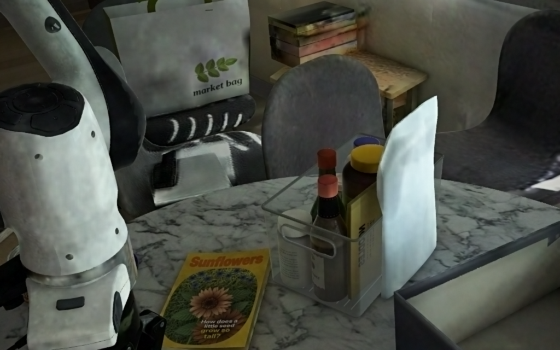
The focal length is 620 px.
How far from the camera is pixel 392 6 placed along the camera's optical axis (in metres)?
2.312

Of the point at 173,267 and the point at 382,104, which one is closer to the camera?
the point at 173,267

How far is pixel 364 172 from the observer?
815mm

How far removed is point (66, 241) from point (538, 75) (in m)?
1.585

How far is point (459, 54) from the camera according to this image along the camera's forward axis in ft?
6.989

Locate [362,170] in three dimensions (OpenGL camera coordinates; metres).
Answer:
(0.109, 0.005, -0.815)

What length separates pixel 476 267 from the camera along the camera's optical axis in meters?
0.700

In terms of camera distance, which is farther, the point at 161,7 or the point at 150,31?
the point at 161,7

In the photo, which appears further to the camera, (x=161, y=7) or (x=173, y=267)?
(x=161, y=7)

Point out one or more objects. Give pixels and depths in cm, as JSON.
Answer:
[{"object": "book", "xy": [294, 21], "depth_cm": 237.2}, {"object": "clear condiment caddy", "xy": [350, 281], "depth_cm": 76.4}, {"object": "white upright slab", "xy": [409, 184], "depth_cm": 78.5}]

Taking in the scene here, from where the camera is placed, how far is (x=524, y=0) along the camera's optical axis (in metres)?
1.839

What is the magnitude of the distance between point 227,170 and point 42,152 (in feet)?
4.354

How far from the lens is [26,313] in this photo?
84.6 centimetres

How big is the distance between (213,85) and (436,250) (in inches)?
52.68

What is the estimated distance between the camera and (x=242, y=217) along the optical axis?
101.0 cm

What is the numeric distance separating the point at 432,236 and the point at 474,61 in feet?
4.477

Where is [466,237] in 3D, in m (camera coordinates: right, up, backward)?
(0.279, -0.094, -0.924)

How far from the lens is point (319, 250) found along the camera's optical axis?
0.775m
